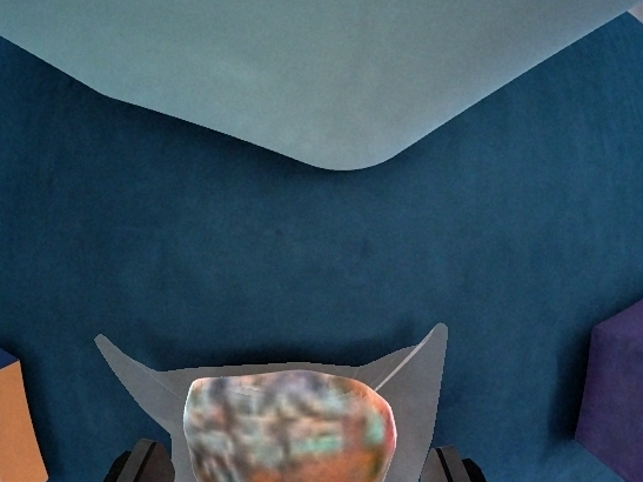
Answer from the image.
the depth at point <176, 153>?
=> The depth of point <176, 153> is 0.099 metres.
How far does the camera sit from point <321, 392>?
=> Along the camera's viewing axis, point <321, 392> is 0.081 metres out.
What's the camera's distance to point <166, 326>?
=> The range from the camera to point <166, 326> is 0.102 metres.
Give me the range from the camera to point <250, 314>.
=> Point <250, 314> lies at roughly 0.103 metres from the camera.
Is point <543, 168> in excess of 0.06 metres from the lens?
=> yes
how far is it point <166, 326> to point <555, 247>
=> The distance of point <166, 326> from point <555, 247> is about 0.153 metres.
